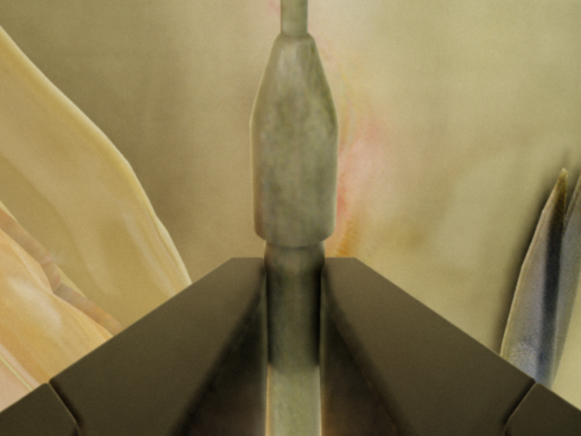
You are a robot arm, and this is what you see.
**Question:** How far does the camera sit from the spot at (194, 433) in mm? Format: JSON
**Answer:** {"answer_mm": 43}

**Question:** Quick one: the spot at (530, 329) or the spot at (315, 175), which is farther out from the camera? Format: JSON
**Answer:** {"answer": "spot at (530, 329)"}

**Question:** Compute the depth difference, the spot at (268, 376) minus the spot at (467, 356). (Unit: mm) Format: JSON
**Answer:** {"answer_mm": 31}

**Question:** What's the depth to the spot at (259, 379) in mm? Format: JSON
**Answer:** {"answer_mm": 65}

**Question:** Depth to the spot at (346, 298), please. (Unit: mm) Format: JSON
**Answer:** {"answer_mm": 62}

